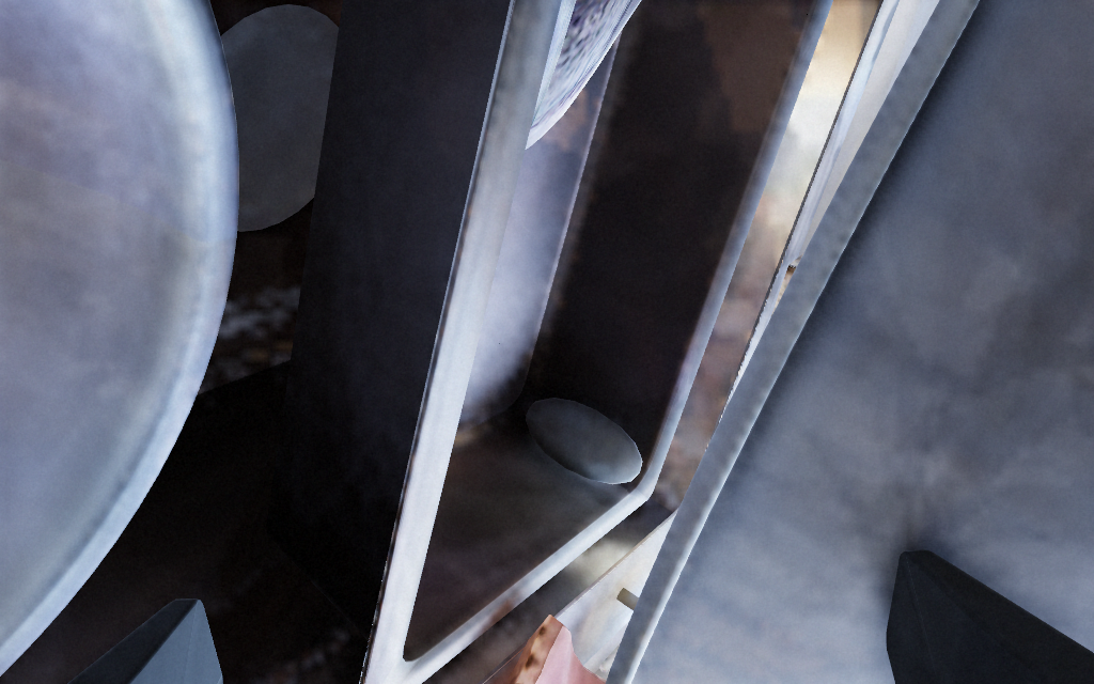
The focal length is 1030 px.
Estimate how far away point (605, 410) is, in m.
0.557
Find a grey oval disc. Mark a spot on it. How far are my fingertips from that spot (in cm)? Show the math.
Where the fingertips would meet: at (550, 619), depth: about 11.4 cm
Grey oval disc: at (607, 445), depth: about 52.6 cm
Forward = object depth - fingertip depth = 52.6 - 11.4 = 41.2 cm
Right of the fingertips: about 3.1 cm
Down from the fingertips: about 2.2 cm
Distance = sqrt(forward^2 + right^2 + down^2) = sqrt(41.2^2 + 3.1^2 + 2.2^2) = 41.4 cm
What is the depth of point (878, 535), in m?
0.112
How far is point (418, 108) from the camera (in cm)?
31.9
